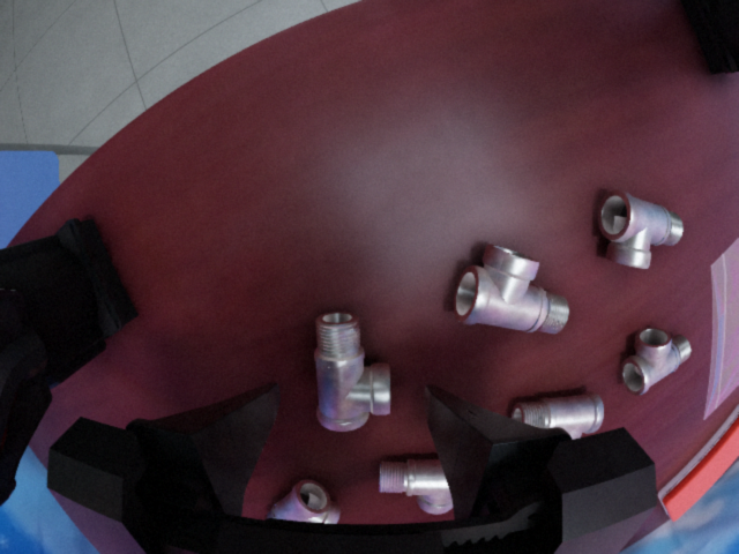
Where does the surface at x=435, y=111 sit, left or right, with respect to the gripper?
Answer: right
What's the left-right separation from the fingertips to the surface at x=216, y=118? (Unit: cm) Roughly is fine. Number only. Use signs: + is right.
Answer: -6
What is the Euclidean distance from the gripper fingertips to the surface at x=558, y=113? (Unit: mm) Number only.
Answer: 169
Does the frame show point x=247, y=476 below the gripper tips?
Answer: yes
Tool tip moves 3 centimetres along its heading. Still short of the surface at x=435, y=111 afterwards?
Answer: no
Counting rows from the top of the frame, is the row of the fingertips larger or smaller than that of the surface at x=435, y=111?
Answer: larger
